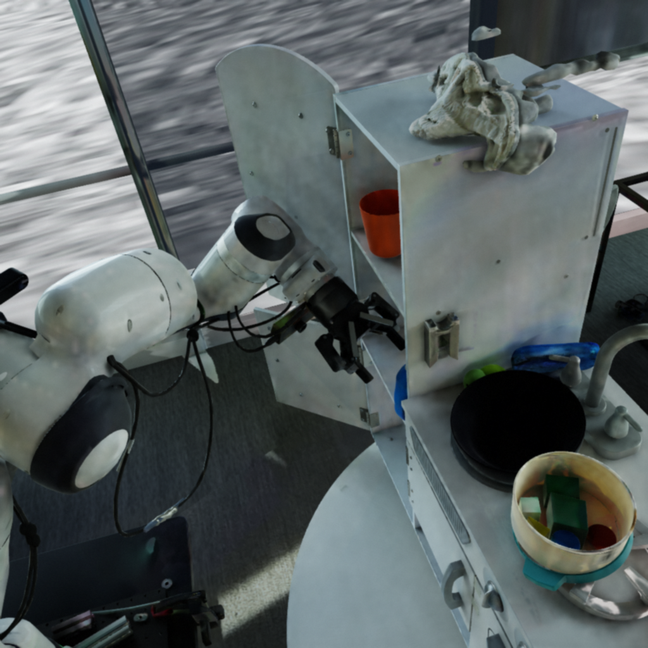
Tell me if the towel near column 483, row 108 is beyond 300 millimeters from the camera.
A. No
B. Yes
B
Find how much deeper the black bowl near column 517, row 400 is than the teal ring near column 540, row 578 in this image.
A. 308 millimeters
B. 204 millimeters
B
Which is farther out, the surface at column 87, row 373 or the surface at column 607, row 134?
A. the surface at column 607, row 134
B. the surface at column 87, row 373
A
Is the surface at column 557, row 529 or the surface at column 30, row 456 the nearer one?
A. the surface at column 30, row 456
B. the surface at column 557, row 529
A
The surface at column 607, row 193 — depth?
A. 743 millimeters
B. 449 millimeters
A
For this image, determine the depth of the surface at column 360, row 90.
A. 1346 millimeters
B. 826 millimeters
B
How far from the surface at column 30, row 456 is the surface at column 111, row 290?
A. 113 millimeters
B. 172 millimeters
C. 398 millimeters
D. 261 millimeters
B
